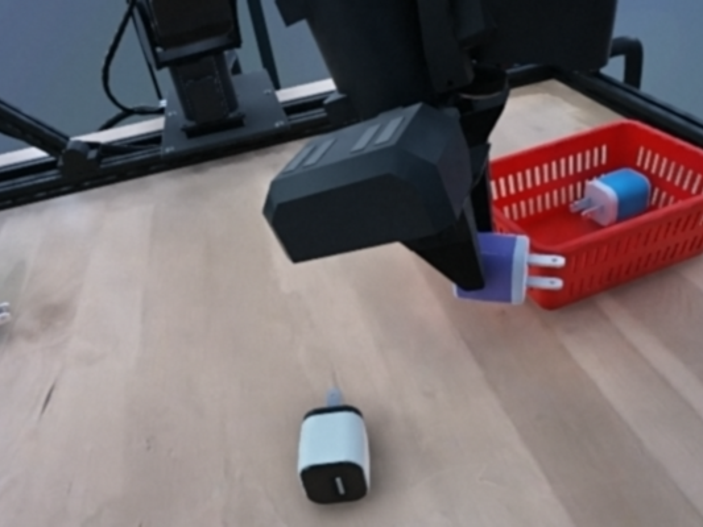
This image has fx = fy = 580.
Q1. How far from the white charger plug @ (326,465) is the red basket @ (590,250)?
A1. 180 millimetres

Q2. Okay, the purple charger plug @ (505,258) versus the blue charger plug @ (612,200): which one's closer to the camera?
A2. The purple charger plug

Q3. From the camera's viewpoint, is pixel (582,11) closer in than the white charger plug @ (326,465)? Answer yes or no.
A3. Yes

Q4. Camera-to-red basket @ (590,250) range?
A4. 311 millimetres

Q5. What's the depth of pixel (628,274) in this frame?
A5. 340 millimetres

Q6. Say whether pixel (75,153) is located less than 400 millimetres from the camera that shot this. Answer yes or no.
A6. No

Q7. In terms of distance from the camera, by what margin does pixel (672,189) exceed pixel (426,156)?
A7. 214 millimetres

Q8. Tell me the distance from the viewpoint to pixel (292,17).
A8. 216 millimetres

